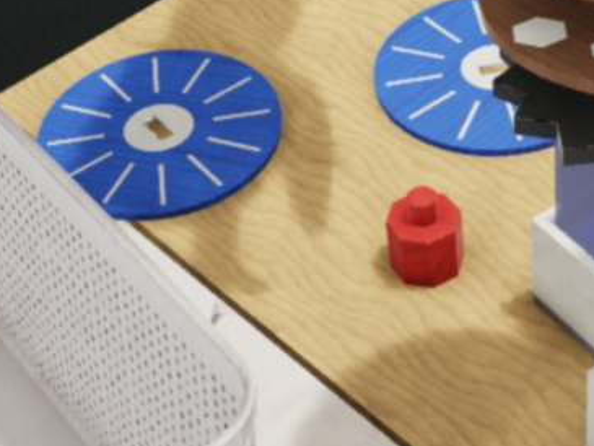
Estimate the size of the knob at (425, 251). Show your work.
Real size: about 4.3 cm
Opposite edges: (421, 185), (428, 287)
Apparent size = sqrt((428 - 421)^2 + (287 - 185)^2) = 102 px
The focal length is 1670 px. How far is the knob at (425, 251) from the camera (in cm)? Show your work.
Distance = focal length * real size / apparent size = 1670 * 4.3 / 102 = 70.4 cm
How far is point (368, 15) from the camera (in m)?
0.806
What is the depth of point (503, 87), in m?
0.482
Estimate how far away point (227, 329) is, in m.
0.664
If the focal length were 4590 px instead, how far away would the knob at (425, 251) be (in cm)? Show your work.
Distance = focal length * real size / apparent size = 4590 * 4.3 / 102 = 193.5 cm
